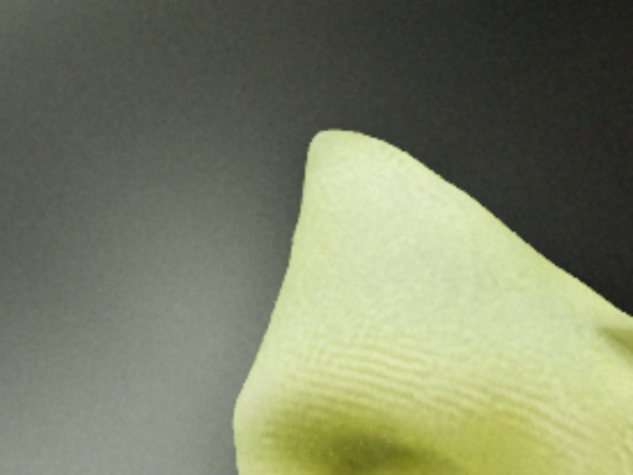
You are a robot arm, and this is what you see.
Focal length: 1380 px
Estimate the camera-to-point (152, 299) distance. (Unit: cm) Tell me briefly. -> About 28.4 centimeters.
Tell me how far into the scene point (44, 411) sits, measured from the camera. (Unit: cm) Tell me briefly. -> It's about 26.7 centimeters away.
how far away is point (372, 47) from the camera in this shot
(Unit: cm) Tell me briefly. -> I'd say 32.9 centimeters.
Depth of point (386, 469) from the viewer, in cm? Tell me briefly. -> 23.3 centimeters or so.
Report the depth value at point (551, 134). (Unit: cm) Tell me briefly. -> Approximately 31.3 centimeters.
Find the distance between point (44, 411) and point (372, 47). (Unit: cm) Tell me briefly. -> My estimate is 12.1 centimeters.
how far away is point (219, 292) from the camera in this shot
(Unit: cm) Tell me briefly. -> Maybe 28.5 centimeters.
